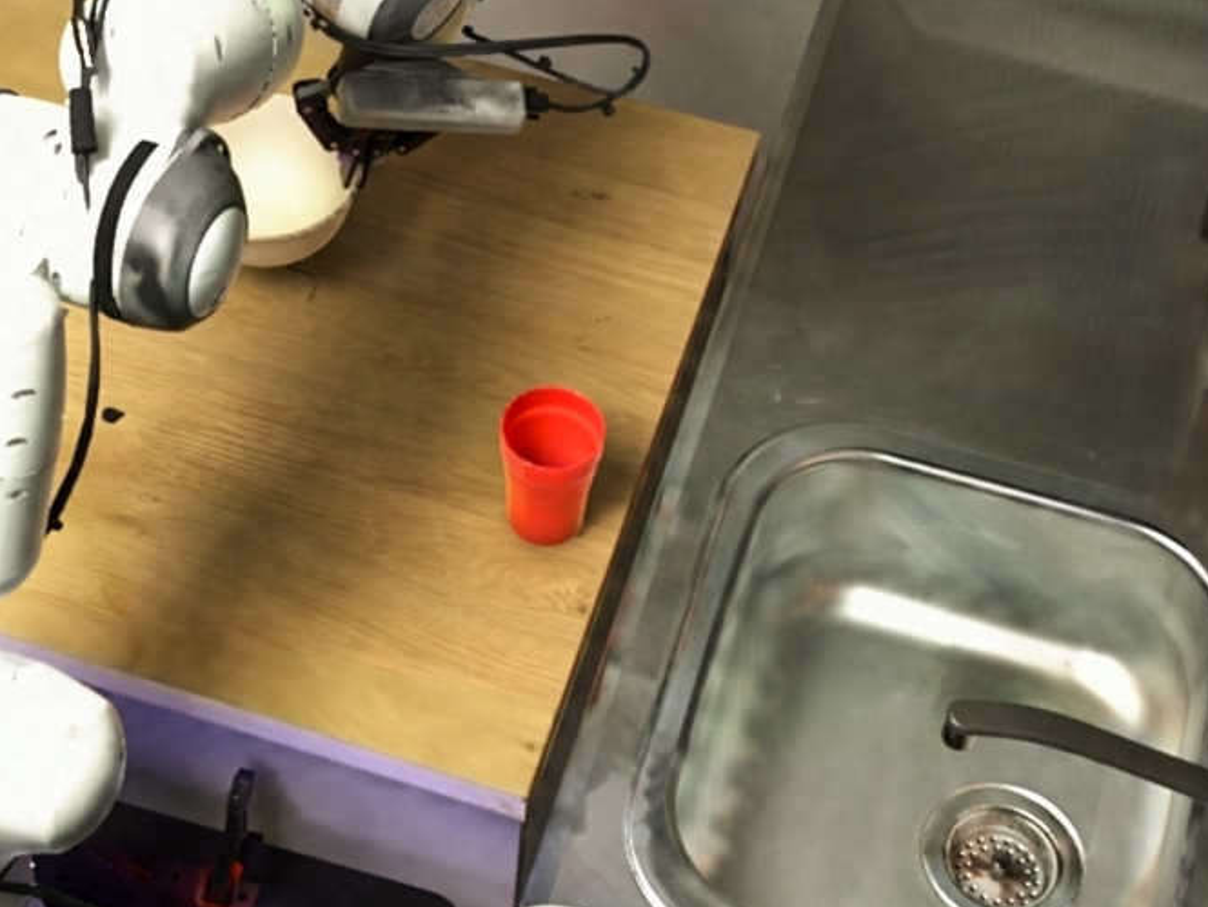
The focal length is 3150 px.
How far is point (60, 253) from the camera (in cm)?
181.0
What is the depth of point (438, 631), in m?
2.23
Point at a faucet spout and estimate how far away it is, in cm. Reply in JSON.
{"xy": [972, 717], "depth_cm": 203.8}
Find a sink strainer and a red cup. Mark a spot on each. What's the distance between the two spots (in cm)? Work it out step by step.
Sink strainer: pixel (1012, 867), depth: about 230.5 cm
Red cup: pixel (553, 495), depth: about 222.2 cm
Difference in the image plane: about 44.6 cm
Depth difference = 230.5 - 222.2 = 8.3 cm
Straight-line distance = sqrt(difference in the image plane^2 + depth difference^2) = sqrt(44.6^2 + 8.3^2) = 45.4 cm
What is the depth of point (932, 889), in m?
2.26
